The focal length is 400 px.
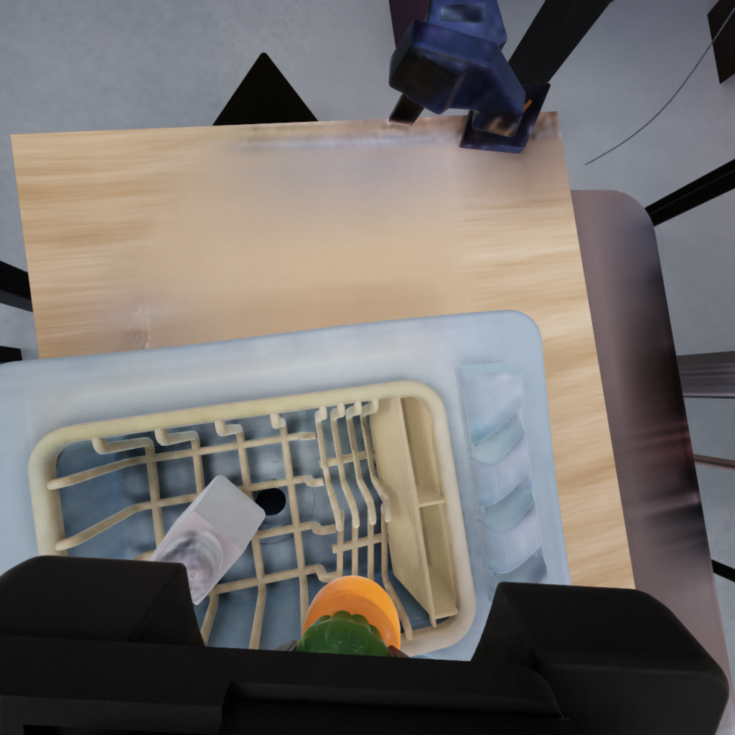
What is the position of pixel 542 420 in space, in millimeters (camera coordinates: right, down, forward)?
(92, 28, 211)

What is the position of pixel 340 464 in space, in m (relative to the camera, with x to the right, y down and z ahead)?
(-0.015, 0.054, 0.224)

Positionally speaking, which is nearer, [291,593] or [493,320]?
[493,320]

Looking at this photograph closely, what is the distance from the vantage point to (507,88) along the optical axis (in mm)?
246

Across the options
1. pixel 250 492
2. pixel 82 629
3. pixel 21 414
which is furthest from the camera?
pixel 250 492

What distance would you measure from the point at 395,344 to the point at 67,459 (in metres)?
0.163

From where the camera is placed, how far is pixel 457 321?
20.8 centimetres

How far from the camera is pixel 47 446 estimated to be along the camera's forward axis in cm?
16.7

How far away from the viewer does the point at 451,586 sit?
0.669 ft

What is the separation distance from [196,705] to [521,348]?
0.680ft

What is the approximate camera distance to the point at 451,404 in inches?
8.04

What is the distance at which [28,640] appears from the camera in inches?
1.41

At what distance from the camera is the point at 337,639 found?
0.123m

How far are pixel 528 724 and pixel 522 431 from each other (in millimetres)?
167

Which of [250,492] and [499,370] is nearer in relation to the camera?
[499,370]

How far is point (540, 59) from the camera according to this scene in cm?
75.2

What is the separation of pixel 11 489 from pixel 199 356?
96mm
